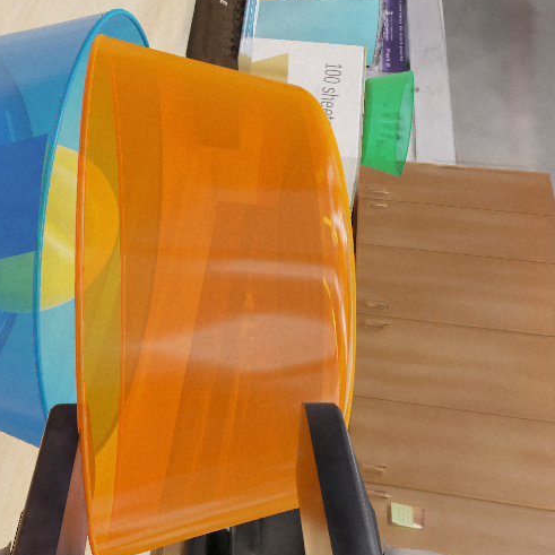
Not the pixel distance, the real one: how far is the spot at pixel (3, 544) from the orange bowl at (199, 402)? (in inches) That's roughly 7.4 in.
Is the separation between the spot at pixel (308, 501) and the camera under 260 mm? Yes.
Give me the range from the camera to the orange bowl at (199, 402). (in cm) About 12.1 cm.
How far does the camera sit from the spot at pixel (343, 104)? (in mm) Somewhere near 769 mm.
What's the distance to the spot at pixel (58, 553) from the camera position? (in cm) Estimated at 9.8 cm.
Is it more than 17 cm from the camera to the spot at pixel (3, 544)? Yes.
